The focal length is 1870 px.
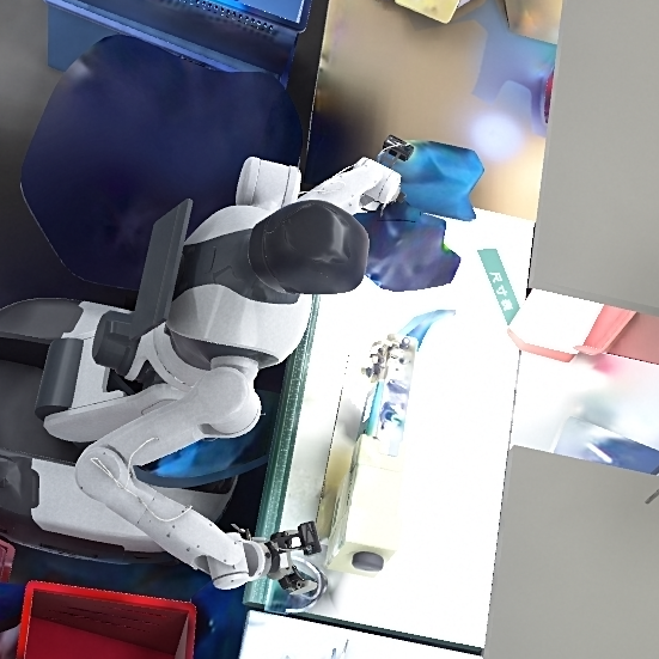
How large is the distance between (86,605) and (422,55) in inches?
64.08

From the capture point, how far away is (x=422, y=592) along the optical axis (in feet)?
13.875

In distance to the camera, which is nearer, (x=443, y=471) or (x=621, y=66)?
(x=621, y=66)

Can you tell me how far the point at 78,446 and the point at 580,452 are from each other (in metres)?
1.238

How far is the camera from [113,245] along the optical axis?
14.837ft

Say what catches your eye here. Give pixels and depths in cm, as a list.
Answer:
- cream sewing machine (345,524): 403.2 cm

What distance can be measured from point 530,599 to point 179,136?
1.943m

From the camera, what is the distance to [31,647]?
4418 mm

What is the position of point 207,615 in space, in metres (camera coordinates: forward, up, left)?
(4.448, -0.680, 0.290)

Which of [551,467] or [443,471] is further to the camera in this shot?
[443,471]

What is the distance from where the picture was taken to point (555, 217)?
334.0 centimetres

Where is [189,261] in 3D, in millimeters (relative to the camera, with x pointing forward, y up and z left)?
(3779, 138, 283)

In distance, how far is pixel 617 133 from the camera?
11.263ft

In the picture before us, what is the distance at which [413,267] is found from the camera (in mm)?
4501

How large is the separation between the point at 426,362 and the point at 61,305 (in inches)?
37.86

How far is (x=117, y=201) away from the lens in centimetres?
455.3

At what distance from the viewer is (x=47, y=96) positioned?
532.8 centimetres

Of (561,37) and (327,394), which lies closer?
(561,37)
